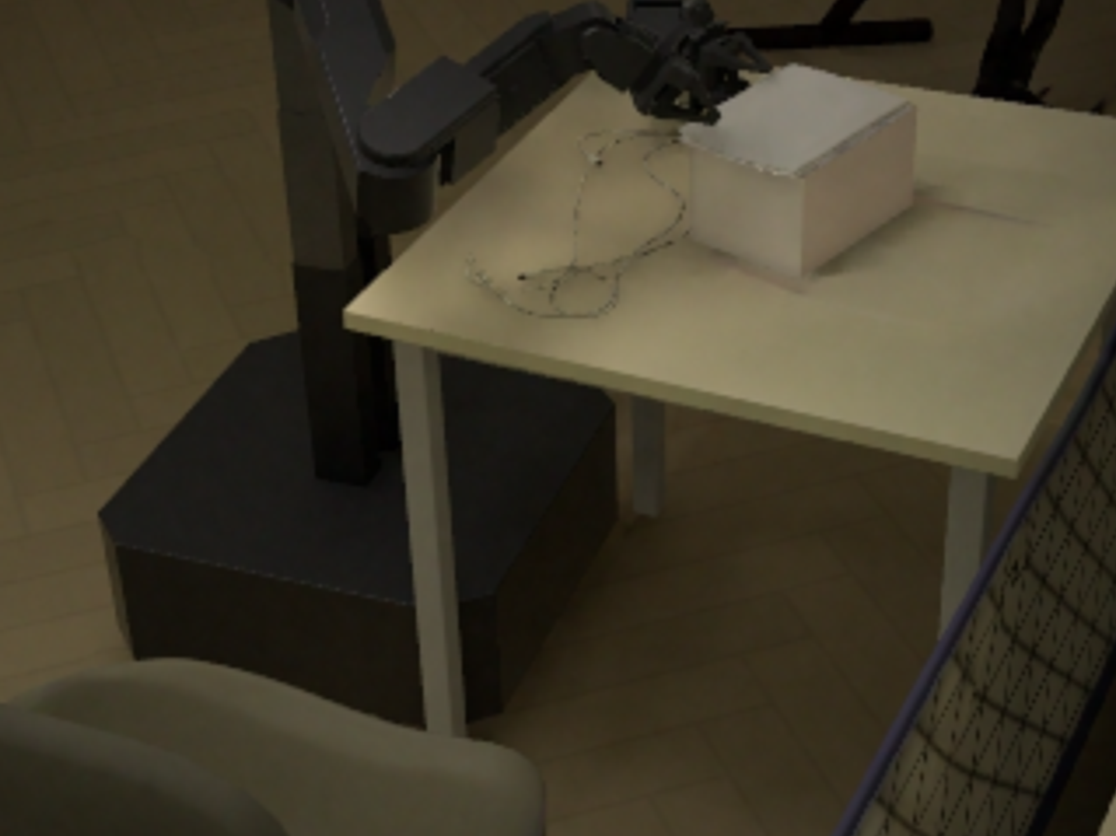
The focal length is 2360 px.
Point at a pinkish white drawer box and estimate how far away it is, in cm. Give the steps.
Location: (883, 173)
Opposite edges: (689, 224), (912, 180)
Span in the image = sqrt((912 - 689)^2 + (224 - 180)^2) = 227 px
Actual span: about 27.8 cm
Depth = focal length * actual span / span in the image = 2360 * 27.8 / 227 = 289.0 cm
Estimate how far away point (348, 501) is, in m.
3.315
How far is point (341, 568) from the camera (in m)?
3.187
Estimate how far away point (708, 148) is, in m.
2.745
